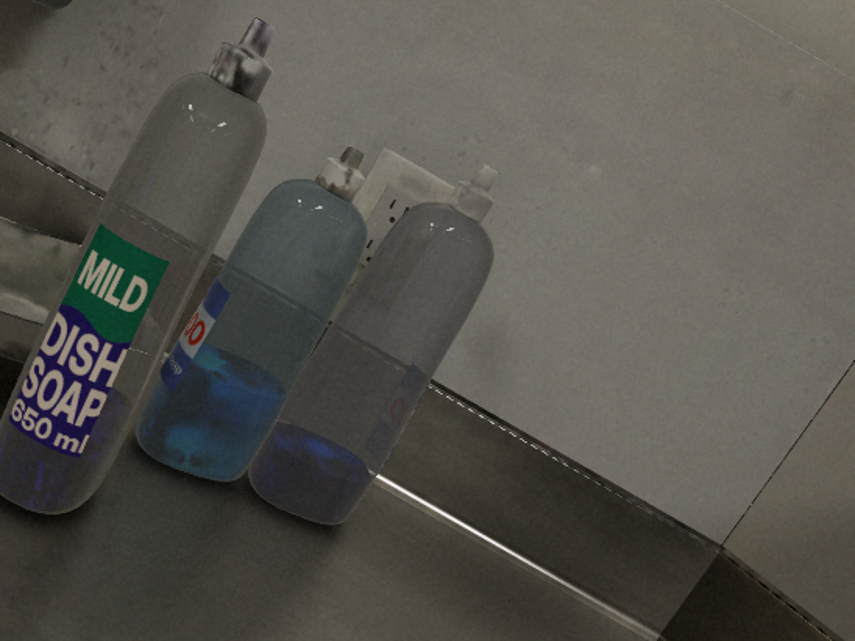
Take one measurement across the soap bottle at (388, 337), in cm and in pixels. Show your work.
Real size ≈ 26.5 cm
Edge pixels: (290, 513), (485, 165)
Apparent size = sqrt((485 - 290)^2 + (513 - 165)^2) = 399 px
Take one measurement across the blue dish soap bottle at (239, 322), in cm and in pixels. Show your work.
Real size ≈ 7.7 cm
Edge pixels: (201, 302), (307, 358)
Apparent size = sqrt((307 - 201)^2 + (358 - 302)^2) = 120 px
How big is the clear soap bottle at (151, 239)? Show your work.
Real size ≈ 23.1 cm
Edge pixels: (24, 508), (224, 87)
Apparent size = sqrt((224 - 24)^2 + (508 - 87)^2) = 466 px
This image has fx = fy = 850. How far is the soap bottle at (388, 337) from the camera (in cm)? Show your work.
Distance = focal length * real size / apparent size = 850 * 26.5 / 399 = 56.5 cm
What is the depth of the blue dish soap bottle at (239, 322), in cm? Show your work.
Distance = focal length * real size / apparent size = 850 * 7.7 / 120 = 54.5 cm
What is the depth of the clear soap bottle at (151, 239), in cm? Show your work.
Distance = focal length * real size / apparent size = 850 * 23.1 / 466 = 42.1 cm
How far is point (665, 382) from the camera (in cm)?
68.9
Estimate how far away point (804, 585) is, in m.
0.664
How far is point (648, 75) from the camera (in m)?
0.650
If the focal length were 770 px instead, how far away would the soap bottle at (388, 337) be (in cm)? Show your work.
Distance = focal length * real size / apparent size = 770 * 26.5 / 399 = 51.1 cm
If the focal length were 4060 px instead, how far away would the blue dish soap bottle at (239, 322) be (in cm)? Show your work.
Distance = focal length * real size / apparent size = 4060 * 7.7 / 120 = 260.5 cm
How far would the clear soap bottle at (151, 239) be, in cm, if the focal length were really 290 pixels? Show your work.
Distance = focal length * real size / apparent size = 290 * 23.1 / 466 = 14.4 cm
